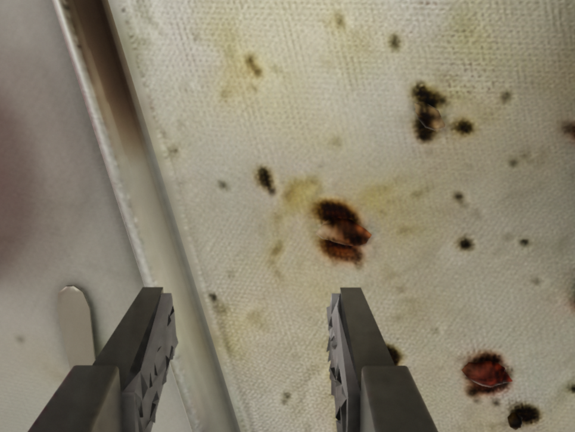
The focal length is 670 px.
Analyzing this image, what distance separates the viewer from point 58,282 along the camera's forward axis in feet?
1.017

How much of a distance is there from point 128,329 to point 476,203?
18.9 centimetres

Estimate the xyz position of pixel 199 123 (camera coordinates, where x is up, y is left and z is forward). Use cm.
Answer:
(3.7, 3.6, 27.2)

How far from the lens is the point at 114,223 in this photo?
0.297 metres

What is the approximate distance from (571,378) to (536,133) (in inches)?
4.66

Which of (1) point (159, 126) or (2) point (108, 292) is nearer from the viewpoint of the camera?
(1) point (159, 126)

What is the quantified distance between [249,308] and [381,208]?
0.075m

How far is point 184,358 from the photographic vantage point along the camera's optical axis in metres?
0.295

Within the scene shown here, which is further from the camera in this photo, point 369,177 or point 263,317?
point 263,317

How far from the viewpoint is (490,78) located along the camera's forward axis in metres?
0.259

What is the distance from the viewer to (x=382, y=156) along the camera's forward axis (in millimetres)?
273

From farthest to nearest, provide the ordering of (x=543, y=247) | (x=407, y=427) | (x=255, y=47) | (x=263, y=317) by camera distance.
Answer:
(x=263, y=317) → (x=543, y=247) → (x=255, y=47) → (x=407, y=427)

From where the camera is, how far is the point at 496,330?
30.1cm

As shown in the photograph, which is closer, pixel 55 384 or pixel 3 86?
pixel 3 86

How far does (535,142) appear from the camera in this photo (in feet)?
0.877

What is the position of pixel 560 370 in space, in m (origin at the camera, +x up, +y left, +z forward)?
(-0.070, -0.124, 0.307)

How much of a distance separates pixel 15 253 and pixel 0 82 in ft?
0.257

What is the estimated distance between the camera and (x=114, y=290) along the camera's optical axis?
0.310 meters

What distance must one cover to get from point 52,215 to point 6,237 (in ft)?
0.084

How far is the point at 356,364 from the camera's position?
115 millimetres

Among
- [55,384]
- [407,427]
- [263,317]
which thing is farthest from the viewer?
[55,384]

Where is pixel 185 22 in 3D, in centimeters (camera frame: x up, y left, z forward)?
(7.4, 3.9, 25.7)
